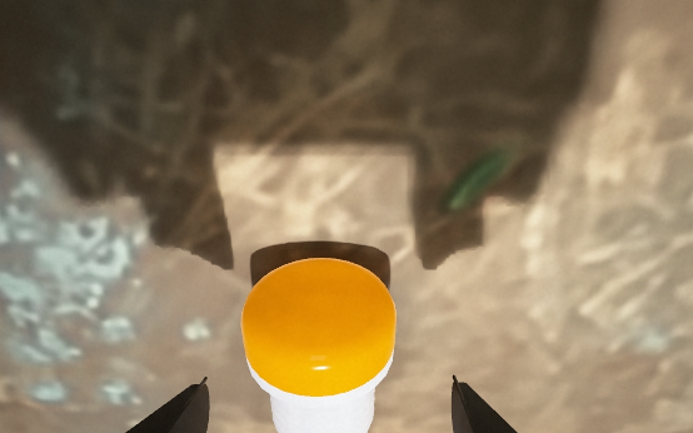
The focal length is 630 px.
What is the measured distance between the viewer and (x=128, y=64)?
10.4cm

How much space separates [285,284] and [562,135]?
55 mm

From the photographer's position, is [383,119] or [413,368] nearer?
[383,119]

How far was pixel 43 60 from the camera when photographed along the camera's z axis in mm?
104

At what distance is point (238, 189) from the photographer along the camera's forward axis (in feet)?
0.38

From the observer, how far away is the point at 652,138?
4.27 inches

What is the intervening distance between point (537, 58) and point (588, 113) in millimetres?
14

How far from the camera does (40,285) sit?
0.13m

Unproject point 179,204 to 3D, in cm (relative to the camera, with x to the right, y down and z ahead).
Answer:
(-3.1, -0.2, 11.7)

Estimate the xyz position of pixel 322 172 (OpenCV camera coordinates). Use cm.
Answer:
(-0.4, -0.8, 11.3)

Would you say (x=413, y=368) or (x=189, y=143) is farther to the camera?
(x=413, y=368)

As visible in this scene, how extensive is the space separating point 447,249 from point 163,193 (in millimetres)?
54

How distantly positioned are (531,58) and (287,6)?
0.04m

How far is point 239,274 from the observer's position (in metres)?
0.12

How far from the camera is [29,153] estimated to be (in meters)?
0.11

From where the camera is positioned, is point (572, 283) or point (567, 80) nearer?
point (567, 80)

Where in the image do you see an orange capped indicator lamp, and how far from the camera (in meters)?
(299,343), 0.101 meters

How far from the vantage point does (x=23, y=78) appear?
0.346ft
